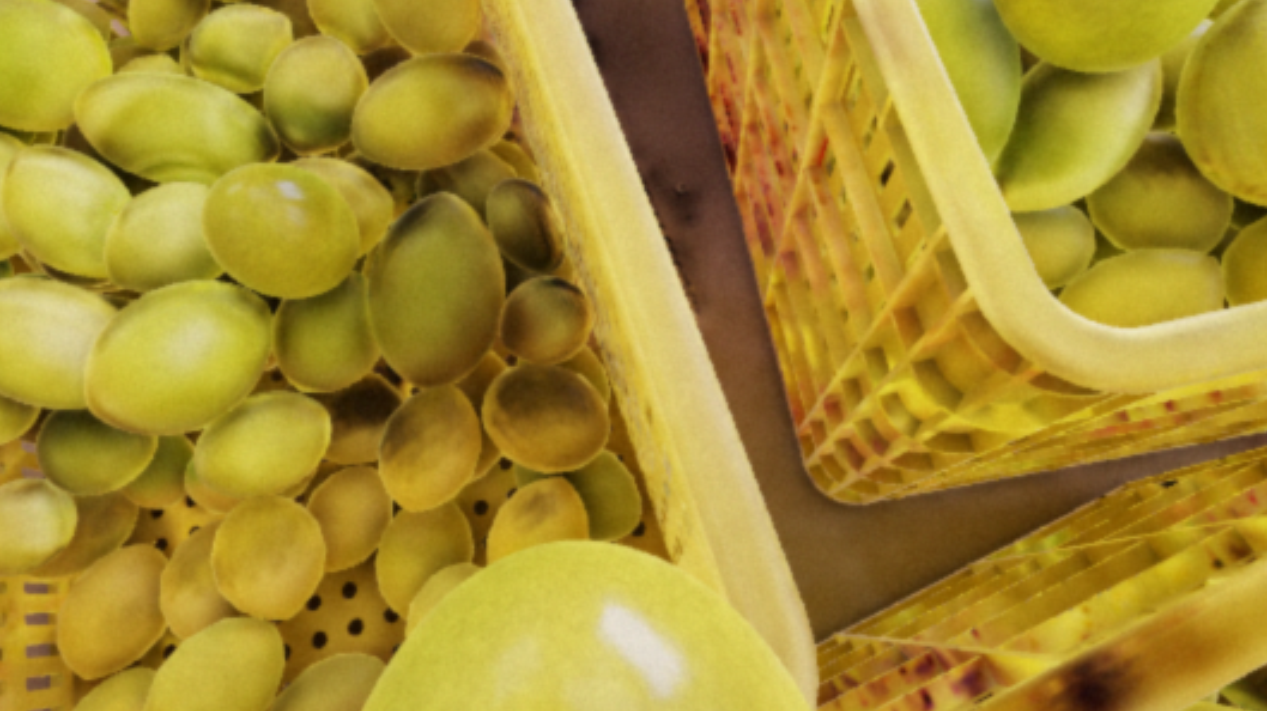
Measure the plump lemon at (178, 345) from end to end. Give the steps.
Physical span ~ 6.3 cm
Edge pixels: (178, 282), (178, 433)
Apparent span = 433 - 282 = 151 px
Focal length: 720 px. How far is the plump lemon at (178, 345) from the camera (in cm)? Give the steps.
Distance = focal length * physical span / apparent span = 720 * 6.3 / 151 = 30.0 cm
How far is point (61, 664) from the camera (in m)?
0.371
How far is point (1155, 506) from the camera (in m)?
0.303
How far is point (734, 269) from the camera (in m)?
0.452
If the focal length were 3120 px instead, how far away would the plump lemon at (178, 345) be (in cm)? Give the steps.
Distance = focal length * physical span / apparent span = 3120 * 6.3 / 151 = 130.2 cm
